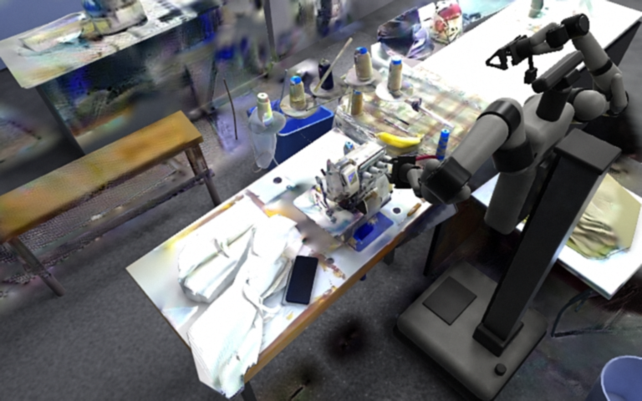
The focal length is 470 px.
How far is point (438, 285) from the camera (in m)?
2.13
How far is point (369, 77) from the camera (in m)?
1.72
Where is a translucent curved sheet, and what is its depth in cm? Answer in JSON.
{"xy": [266, 150], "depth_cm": 162.7}
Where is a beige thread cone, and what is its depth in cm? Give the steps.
Position in the image: (296, 86)
Edge pixels: (294, 76), (298, 108)
Apparent span = sqrt((298 - 294)**2 + (108 - 76)**2) = 32 px
Physical span ~ 11.6 cm
Distance from the camera = focal length * physical span / apparent span = 470 * 11.6 / 32 = 170.4 cm
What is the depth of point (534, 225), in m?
1.40
